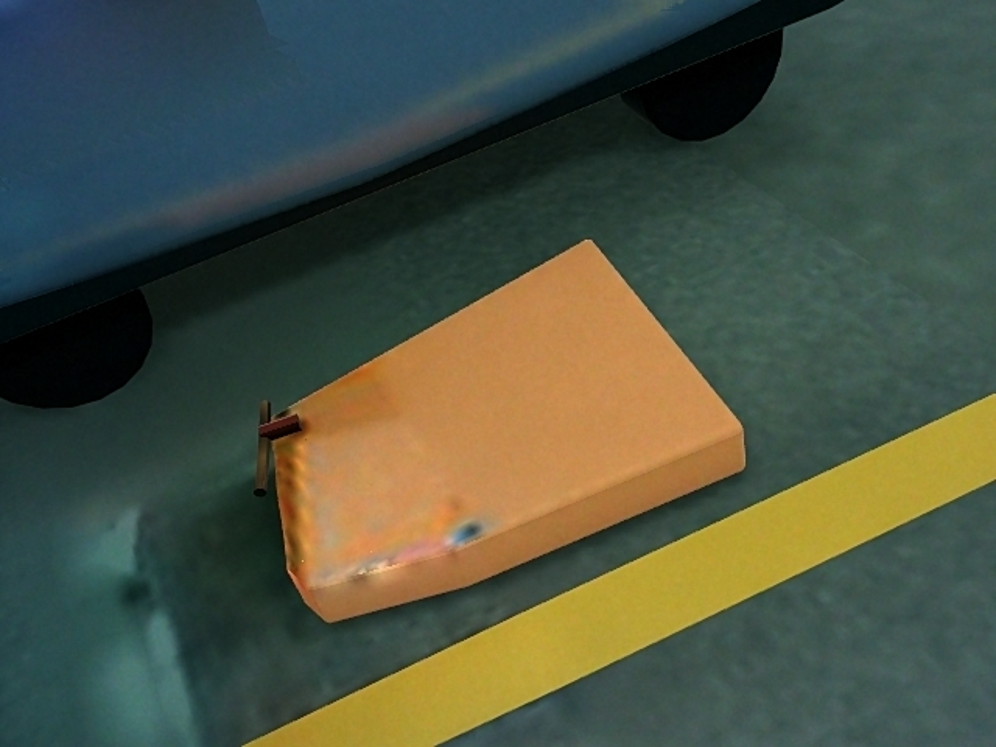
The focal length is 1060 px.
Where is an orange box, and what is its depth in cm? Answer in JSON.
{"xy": [408, 459], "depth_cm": 55.3}
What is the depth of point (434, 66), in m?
0.583
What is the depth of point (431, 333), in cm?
62.6
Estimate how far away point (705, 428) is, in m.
0.525
